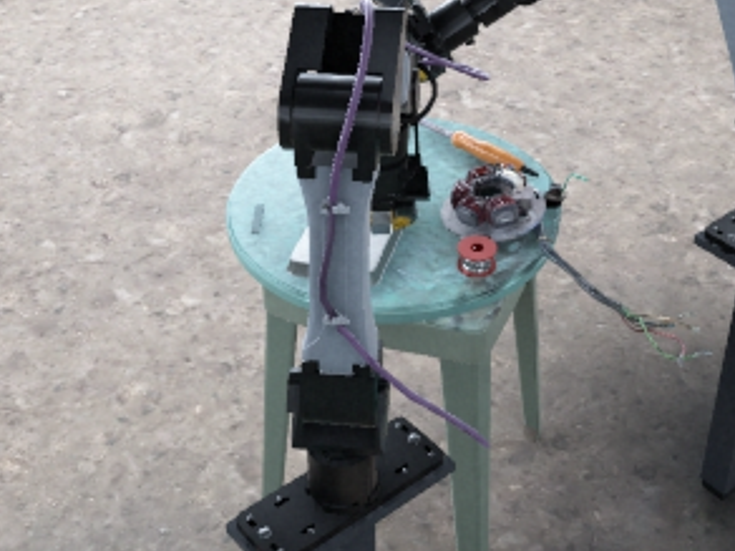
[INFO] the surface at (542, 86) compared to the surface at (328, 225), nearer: The surface at (328, 225)
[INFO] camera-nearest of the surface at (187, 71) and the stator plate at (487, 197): The stator plate at (487, 197)
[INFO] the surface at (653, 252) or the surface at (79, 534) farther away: The surface at (653, 252)
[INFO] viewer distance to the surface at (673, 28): 9 feet
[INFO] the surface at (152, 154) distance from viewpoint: 8 feet
